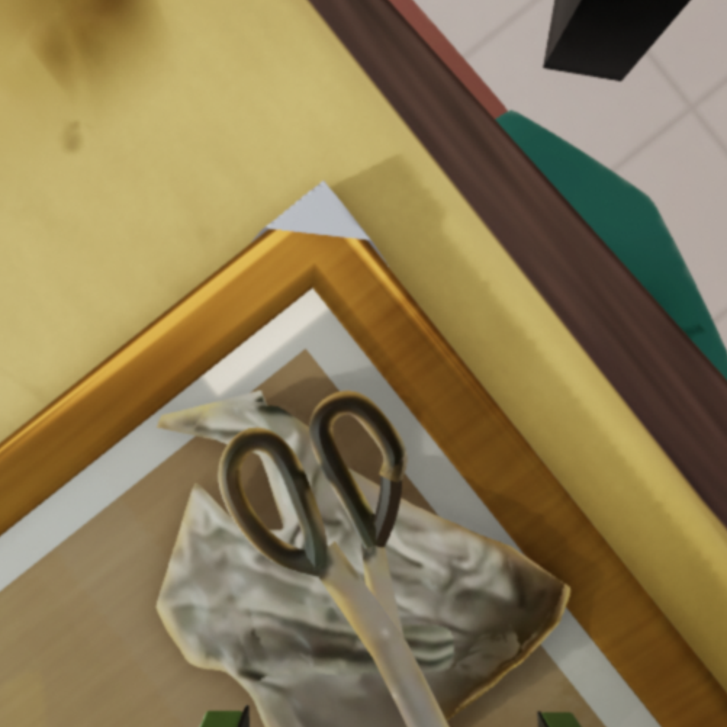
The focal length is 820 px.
How far off is the scissors at pixel (x=372, y=608) from whoever took this picture? Round it. Tell me briefly.
Answer:
The depth of the scissors at pixel (x=372, y=608) is 33 cm.
Looking at this photo, what's the depth of the spot at (x=437, y=662)? Round it. Tell me briefly.
Answer:
The depth of the spot at (x=437, y=662) is 34 cm.
What's the distance from my viewpoint to the spot at (x=280, y=489)? Round it. Tell me briefly.
Answer:
The camera sees the spot at (x=280, y=489) at a depth of 35 cm.
Taking 60 cm as the threshold, is the spot at (x=380, y=665) beyond it from the camera? Write 1 for yes and 0 for no.
Answer:
0
Depth estimate for the spot at (x=286, y=533), please. Round it. Tell me briefly.
Answer:
In camera coordinates, the spot at (x=286, y=533) has a depth of 35 cm.
